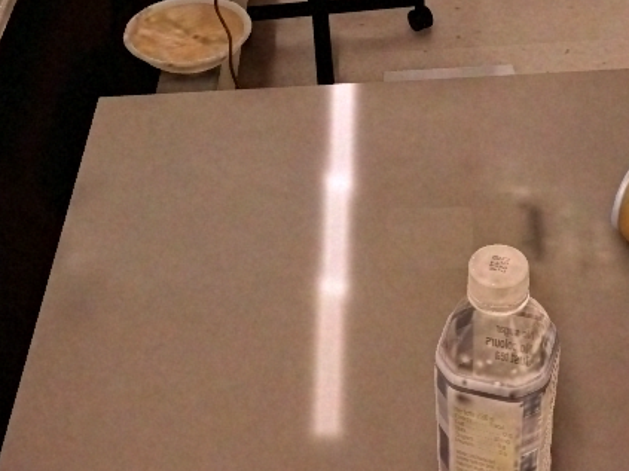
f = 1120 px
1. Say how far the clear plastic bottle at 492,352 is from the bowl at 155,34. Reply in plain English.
Just about 1.40 m.
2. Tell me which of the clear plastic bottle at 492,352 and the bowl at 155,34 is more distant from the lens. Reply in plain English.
That would be the bowl.
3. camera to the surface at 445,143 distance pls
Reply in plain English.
Maybe 0.92 m.
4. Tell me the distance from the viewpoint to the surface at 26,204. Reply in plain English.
Approximately 1.36 m.
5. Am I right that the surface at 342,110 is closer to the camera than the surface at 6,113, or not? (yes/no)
Yes
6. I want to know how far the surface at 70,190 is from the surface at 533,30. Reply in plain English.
Estimated: 1.32 m.
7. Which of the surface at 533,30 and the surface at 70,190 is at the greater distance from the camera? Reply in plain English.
The surface at 533,30, by depth.
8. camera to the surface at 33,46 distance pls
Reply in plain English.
The camera is 1.40 m from the surface at 33,46.
